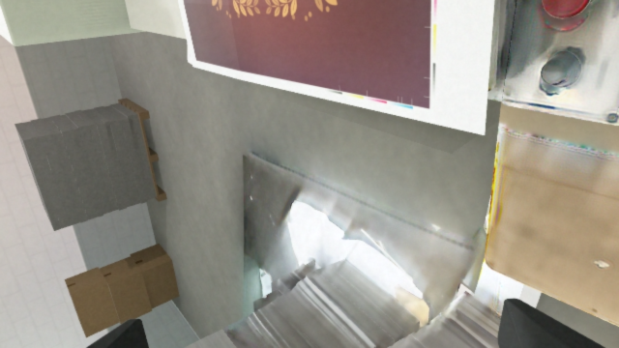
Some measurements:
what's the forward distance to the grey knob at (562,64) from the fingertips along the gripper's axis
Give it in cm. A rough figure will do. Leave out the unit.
29

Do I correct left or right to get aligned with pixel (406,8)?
right

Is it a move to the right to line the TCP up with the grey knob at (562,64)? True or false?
true

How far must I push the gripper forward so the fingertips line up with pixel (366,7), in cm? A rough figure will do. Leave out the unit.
32

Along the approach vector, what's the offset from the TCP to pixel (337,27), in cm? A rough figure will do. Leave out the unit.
35

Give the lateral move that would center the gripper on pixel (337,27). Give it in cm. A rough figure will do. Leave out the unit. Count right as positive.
2

